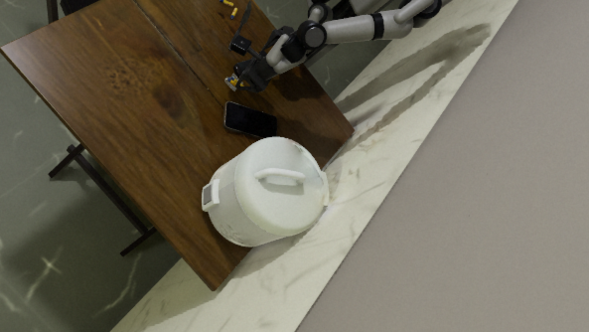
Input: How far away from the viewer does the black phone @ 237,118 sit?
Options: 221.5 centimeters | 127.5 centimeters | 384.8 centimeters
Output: 127.5 centimeters
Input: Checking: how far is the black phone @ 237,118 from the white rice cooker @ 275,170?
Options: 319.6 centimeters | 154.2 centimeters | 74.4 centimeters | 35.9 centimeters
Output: 35.9 centimeters
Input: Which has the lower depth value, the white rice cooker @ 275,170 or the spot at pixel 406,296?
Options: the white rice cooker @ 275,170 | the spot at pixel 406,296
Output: the spot at pixel 406,296
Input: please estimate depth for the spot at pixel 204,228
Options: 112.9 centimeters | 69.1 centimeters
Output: 112.9 centimeters
